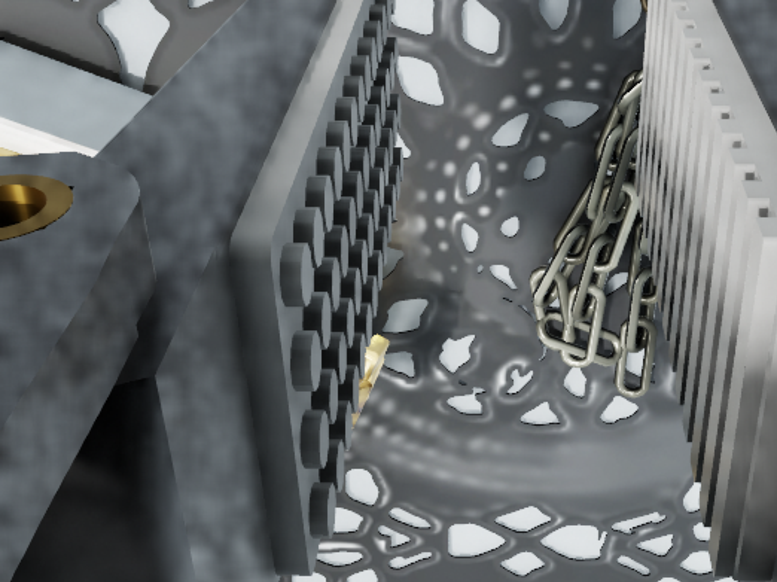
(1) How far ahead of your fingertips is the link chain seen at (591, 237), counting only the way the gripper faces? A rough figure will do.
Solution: 6 centimeters
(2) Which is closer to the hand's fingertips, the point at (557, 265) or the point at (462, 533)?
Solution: the point at (557, 265)
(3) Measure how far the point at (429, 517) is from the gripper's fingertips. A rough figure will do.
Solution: 12 centimeters
